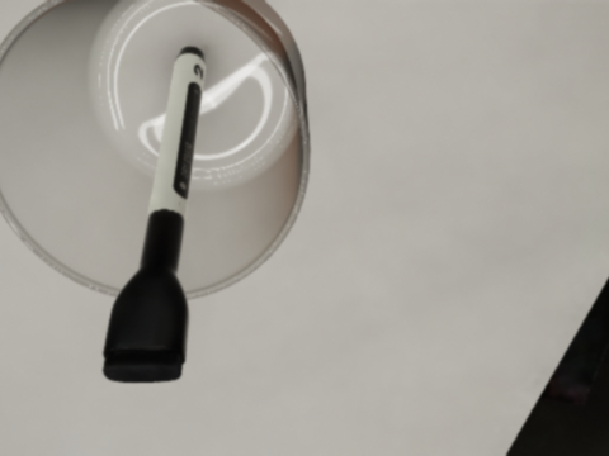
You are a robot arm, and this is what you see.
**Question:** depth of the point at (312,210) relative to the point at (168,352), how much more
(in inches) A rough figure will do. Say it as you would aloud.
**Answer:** four inches

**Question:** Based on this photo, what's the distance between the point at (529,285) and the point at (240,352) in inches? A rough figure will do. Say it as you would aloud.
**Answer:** five inches

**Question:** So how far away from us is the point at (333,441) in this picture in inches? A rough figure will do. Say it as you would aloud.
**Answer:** twelve inches

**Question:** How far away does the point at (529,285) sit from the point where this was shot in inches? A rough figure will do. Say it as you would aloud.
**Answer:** eleven inches

